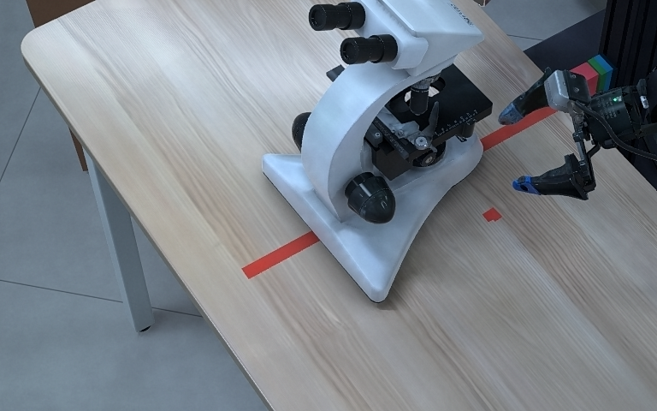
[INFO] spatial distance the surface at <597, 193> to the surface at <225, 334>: 0.53 m
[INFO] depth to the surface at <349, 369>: 1.87 m
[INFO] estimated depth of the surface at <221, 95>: 2.13 m
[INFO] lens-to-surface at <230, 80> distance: 2.15 m
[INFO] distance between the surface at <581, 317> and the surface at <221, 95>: 0.60 m
